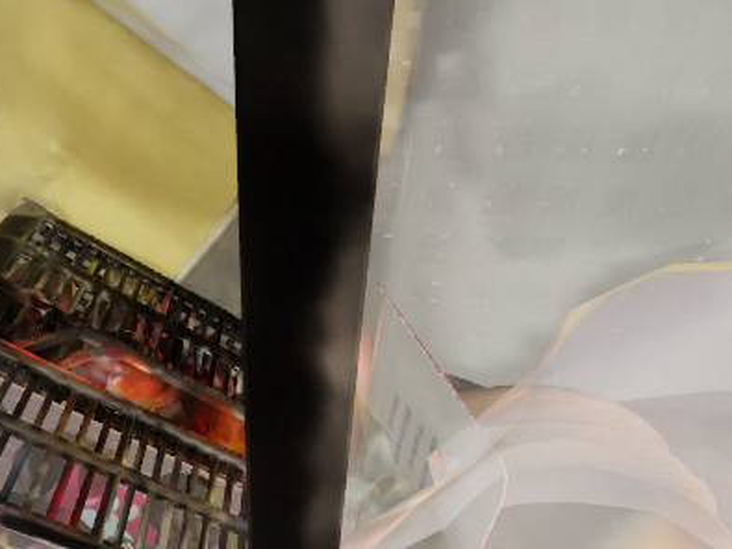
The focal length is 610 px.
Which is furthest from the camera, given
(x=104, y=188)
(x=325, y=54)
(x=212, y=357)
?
(x=212, y=357)

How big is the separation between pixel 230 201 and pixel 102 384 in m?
0.163

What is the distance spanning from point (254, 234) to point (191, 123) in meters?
0.398

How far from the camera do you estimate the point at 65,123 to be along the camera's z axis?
0.405 metres

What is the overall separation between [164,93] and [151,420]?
8.63 inches

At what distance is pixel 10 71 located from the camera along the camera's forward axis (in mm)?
381

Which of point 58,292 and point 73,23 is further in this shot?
point 58,292

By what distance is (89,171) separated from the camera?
1.403ft

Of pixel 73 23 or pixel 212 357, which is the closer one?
pixel 73 23

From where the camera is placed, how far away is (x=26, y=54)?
0.376 meters

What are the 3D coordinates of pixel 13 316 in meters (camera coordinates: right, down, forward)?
(-0.233, 0.028, 0.380)

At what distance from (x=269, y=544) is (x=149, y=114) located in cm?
39.1

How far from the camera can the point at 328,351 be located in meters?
0.057

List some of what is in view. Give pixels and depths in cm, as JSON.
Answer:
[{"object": "black crates", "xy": [4, 247], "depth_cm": 38.5}]

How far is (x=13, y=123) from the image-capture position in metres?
0.401

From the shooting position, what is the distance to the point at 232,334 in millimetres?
505

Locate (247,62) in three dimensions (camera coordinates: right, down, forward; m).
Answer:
(-0.008, -0.015, 0.041)

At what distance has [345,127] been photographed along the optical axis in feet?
0.148
